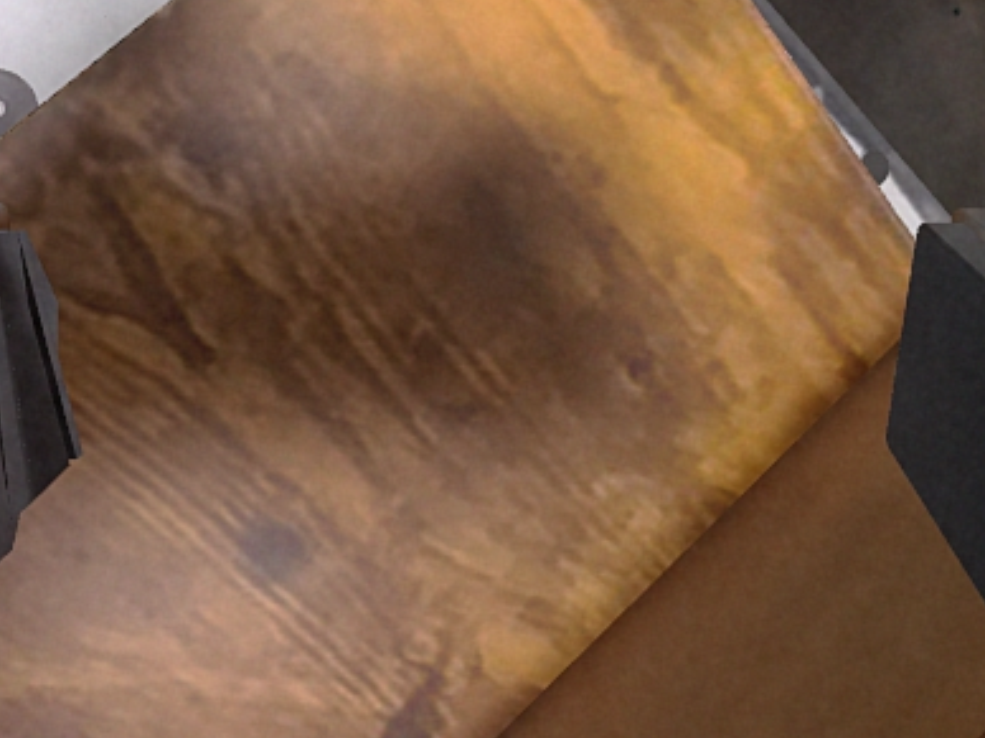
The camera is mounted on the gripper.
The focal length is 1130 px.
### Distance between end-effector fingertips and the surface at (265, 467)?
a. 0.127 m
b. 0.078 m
a

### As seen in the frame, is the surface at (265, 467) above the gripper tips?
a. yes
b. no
b

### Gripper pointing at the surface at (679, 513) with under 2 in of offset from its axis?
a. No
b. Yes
a

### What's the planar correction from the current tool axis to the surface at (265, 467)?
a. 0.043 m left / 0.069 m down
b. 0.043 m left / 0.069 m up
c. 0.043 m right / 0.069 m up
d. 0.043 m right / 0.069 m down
a

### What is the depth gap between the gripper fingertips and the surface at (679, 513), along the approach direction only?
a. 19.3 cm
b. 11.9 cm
b

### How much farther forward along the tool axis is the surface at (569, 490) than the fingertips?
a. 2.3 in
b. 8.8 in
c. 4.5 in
c

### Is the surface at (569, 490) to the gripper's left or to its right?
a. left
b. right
b

